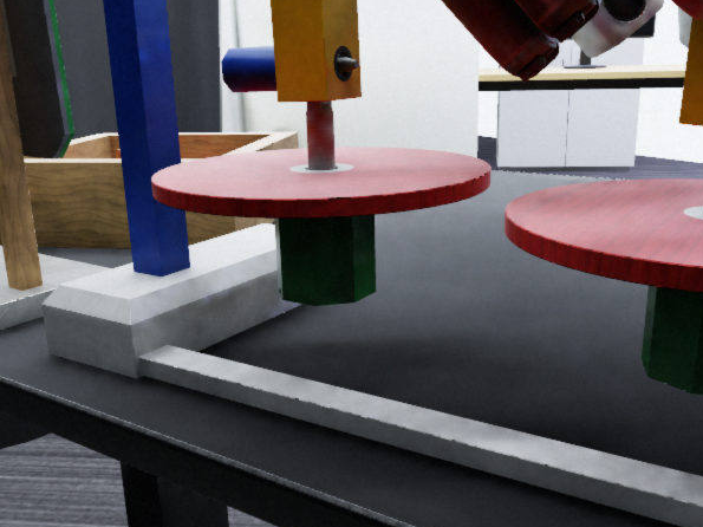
**Question:** Now determine: the yellow block at (323,6) or the red disc at (664,222), which is farther from the camera?
**Answer:** yellow block

**Question:** What's the distance from my viewpoint to pixel (160,0), in inches? No need to be exact. Just the number.
**Answer:** 13

**Question:** Which has the larger depth value, pixel (266,258) or pixel (84,524)?
**Answer:** pixel (84,524)

